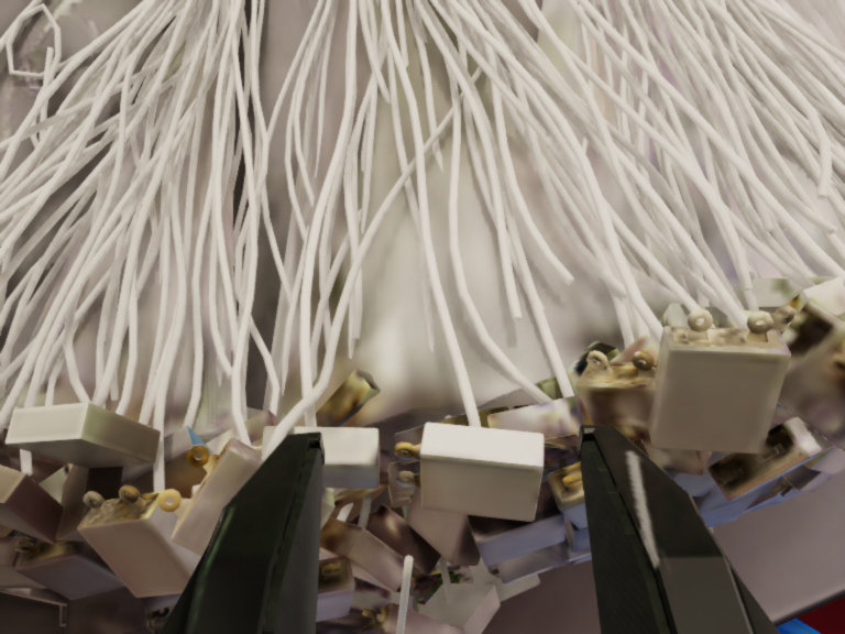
* **left or right from the jaws to the wired component near 217,495:** left
* **distance from fingertips to the surface at 590,268 (m):** 0.167
* **the surface at 802,47 left-right relation to gripper:** right
* **the wired component near 217,495 distance from viewpoint (m):** 0.173
* **forward fingertip travel left to the surface at 802,47 (m):** 0.367
* **axial distance tip to the surface at 248,320 (m):** 0.143
